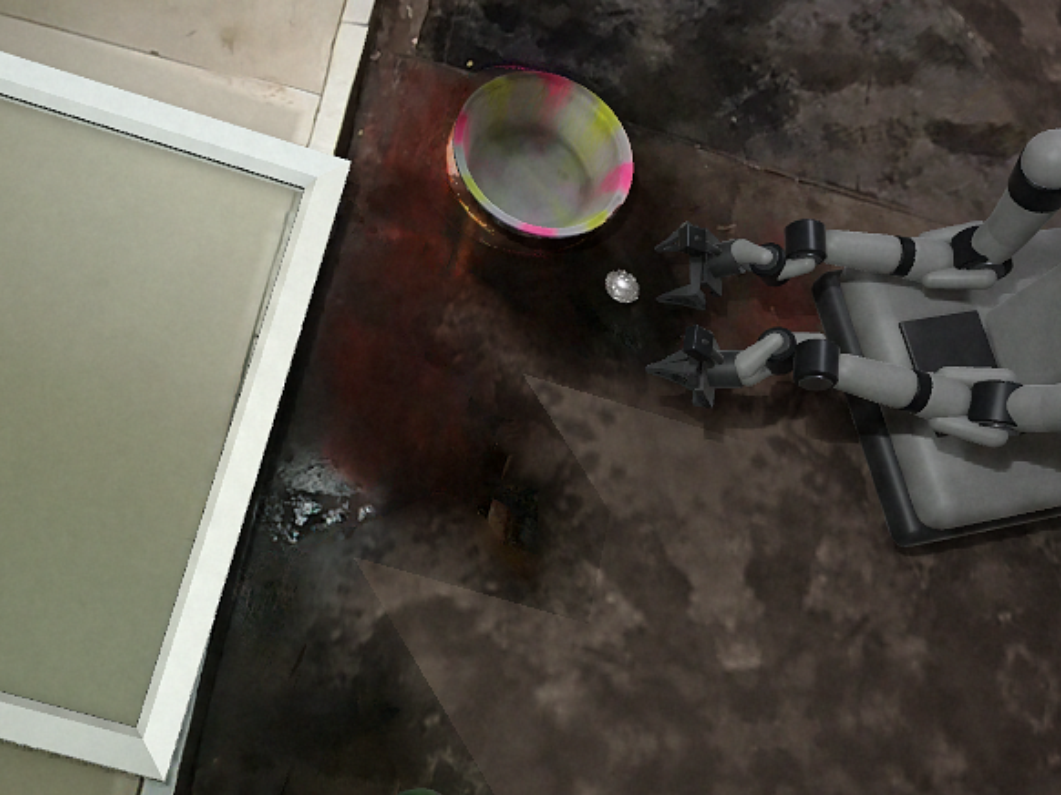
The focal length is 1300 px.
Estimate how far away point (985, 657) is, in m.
2.20
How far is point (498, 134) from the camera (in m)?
2.31
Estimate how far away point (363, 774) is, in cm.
194.3
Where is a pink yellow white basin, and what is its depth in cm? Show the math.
Location: (527, 155)
Edges: (453, 154), (632, 154)
Size in the image = 632 - 453 = 179 px
Real size: about 31.6 cm
Distance from the camera = focal length * real size / size in the image = 1300 * 31.6 / 179 = 229.5 cm
